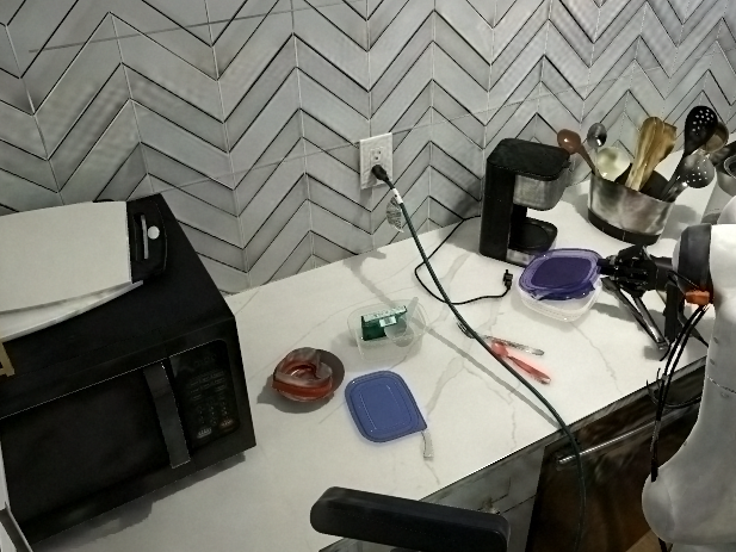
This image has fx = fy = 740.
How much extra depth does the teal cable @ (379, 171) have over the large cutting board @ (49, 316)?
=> 48 centimeters
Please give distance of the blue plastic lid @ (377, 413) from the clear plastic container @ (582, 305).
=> 53 centimeters
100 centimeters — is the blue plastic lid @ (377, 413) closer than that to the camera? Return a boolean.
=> false
